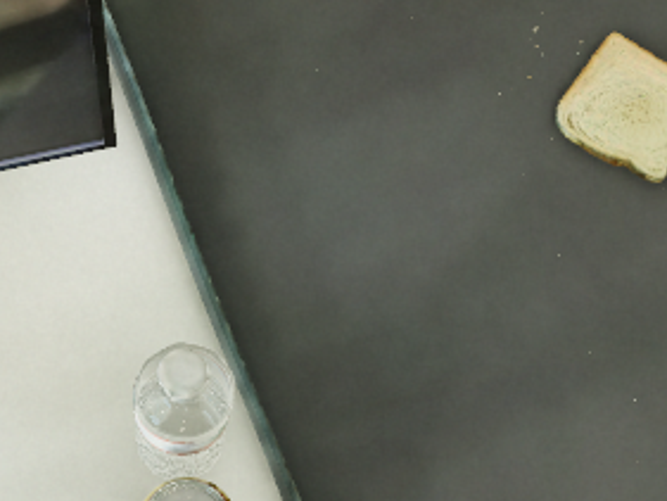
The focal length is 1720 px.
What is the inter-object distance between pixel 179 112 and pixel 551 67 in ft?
0.980

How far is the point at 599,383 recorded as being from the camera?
1.289 m

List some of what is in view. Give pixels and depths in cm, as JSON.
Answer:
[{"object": "bread slice", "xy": [658, 129], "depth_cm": 135.4}, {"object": "water bottle", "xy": [174, 435], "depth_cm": 110.3}, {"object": "dark grey tray", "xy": [466, 312], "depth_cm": 130.2}]

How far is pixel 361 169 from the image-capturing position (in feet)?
4.384

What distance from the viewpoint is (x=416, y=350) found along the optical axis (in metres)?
1.289

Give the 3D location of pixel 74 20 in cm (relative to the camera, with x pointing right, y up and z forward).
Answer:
(-15.4, 13.8, 105.0)

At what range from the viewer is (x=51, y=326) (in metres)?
1.281

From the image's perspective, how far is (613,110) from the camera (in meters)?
1.357

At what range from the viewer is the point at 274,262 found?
4.284 feet

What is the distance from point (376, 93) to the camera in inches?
53.51

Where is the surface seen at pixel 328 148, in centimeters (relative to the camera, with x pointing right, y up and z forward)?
(-0.3, 7.9, 134.1)

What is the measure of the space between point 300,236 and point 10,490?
28.4 centimetres

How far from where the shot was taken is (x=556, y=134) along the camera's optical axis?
1358 mm
